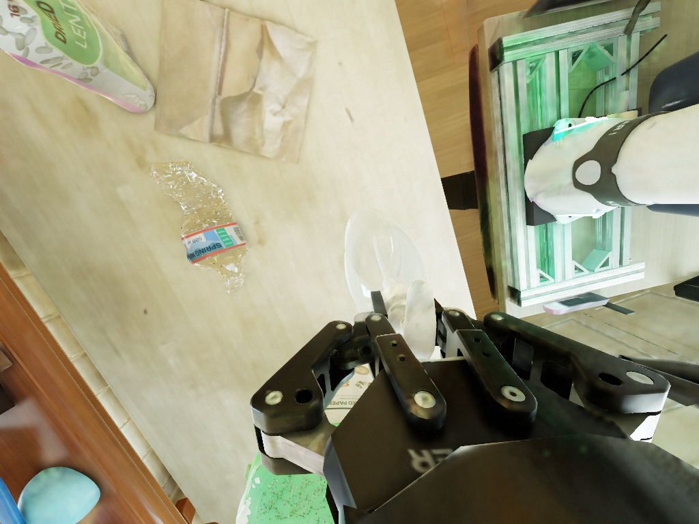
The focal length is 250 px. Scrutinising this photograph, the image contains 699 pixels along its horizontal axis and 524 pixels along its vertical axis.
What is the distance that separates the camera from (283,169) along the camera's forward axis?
0.37 meters

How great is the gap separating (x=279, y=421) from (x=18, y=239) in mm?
566

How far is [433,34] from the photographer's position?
110.8 centimetres

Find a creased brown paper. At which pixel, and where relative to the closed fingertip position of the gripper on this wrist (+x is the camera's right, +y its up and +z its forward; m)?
(257, 95), offset (-0.161, 0.259, 0.168)

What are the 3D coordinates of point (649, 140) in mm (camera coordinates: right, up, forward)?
(351, 142, 289)

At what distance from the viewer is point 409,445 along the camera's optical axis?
0.06 m

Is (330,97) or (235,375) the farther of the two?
(235,375)

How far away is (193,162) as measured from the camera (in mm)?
361

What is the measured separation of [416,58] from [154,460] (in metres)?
1.62

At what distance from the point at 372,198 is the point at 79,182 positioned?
42.9cm

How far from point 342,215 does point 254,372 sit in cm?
31.9

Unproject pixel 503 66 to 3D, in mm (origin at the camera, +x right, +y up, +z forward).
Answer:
(267, 339, 428)

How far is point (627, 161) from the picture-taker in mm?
308

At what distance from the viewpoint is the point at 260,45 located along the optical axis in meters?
0.33

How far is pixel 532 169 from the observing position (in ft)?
1.45

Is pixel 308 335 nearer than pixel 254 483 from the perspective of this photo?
No

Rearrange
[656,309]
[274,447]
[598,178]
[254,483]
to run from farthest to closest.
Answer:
1. [656,309]
2. [598,178]
3. [254,483]
4. [274,447]

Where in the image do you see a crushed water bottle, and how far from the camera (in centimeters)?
(216, 233), 34.2 centimeters

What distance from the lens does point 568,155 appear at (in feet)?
1.26
